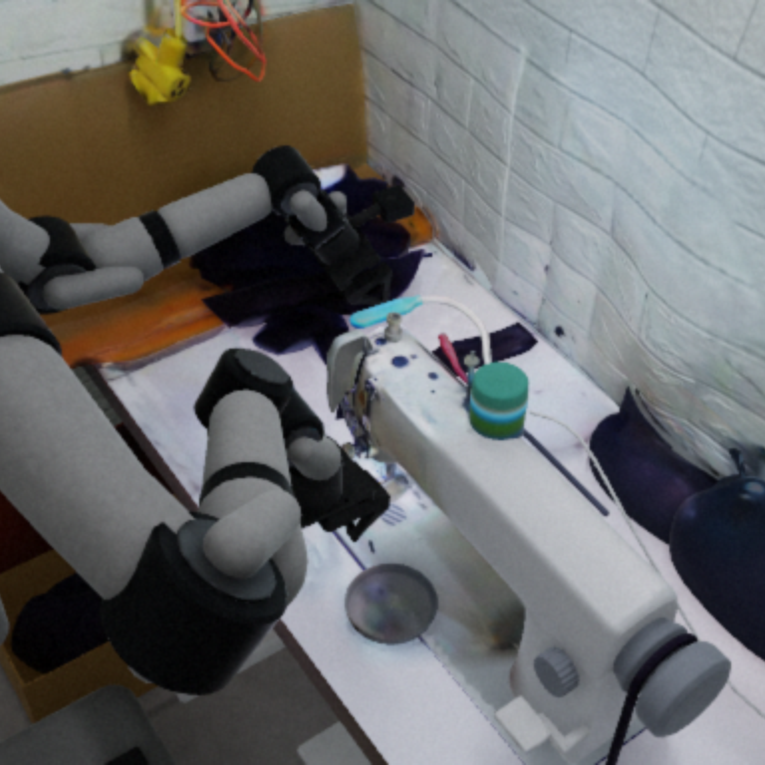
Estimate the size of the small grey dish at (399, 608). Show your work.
Real size ≈ 9.9 cm
Edges: (345, 604), (437, 604)
Size in pixels = 437 - 345 = 92 px
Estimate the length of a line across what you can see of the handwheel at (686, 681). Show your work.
Real size ≈ 8.9 cm
Edges: (644, 724), (718, 650)
Size in pixels = √((718 - 644)² + (724 - 650)²) = 105 px
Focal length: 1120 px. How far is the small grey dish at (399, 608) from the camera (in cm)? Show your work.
Distance = focal length × real size / size in pixels = 1120 × 9.9 / 92 = 120.5 cm
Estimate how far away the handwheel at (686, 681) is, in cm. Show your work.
Distance = focal length × real size / size in pixels = 1120 × 8.9 / 105 = 94.9 cm
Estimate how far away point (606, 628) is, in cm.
94.8
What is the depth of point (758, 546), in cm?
116.0
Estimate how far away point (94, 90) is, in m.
1.448
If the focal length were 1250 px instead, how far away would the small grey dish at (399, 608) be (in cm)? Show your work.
Distance = focal length × real size / size in pixels = 1250 × 9.9 / 92 = 134.5 cm
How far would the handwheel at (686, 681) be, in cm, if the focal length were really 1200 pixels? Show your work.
Distance = focal length × real size / size in pixels = 1200 × 8.9 / 105 = 101.7 cm
